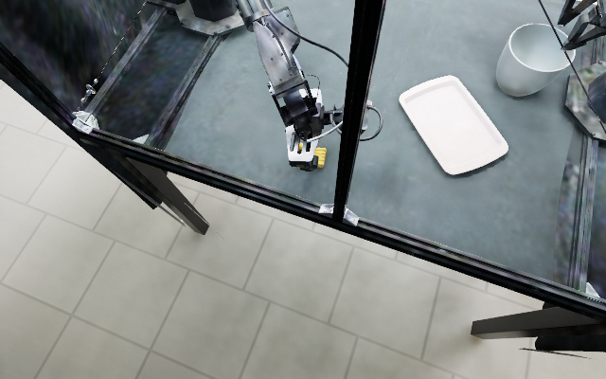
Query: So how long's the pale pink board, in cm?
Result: 22.5 cm
